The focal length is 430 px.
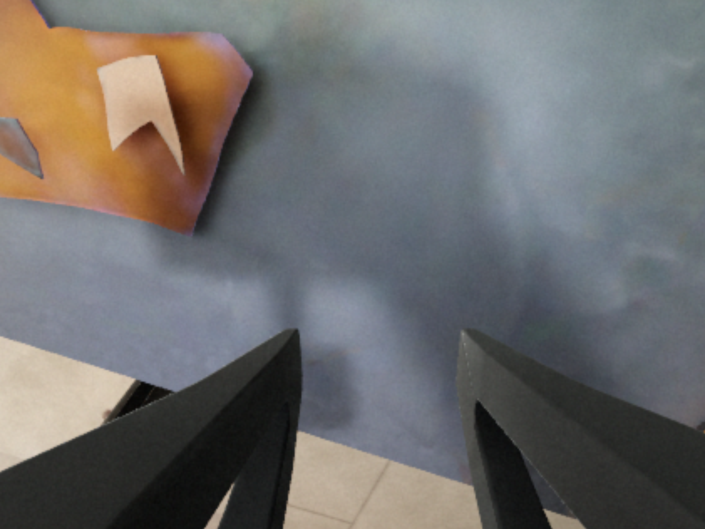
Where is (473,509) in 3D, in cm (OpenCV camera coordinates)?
(40.1, 80.4, 145.7)

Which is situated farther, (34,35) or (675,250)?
(675,250)

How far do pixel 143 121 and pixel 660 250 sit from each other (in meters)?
0.200

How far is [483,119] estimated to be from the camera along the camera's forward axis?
0.149 meters

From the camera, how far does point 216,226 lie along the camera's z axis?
0.171 metres

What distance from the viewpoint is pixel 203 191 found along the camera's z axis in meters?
0.162

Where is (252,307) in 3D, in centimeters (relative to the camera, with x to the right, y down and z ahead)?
(-4.2, 1.8, 18.6)

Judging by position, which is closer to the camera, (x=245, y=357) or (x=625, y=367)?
(x=245, y=357)

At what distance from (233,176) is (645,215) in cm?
15.7

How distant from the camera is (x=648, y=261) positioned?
16.9 centimetres

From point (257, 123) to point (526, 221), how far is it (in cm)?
10.8

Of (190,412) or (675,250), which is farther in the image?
(675,250)

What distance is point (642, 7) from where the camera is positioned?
132 millimetres

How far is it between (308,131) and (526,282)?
10.5cm

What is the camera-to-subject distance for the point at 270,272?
17.8 centimetres

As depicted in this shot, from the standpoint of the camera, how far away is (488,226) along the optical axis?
0.545ft

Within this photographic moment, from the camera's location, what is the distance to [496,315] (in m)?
0.183

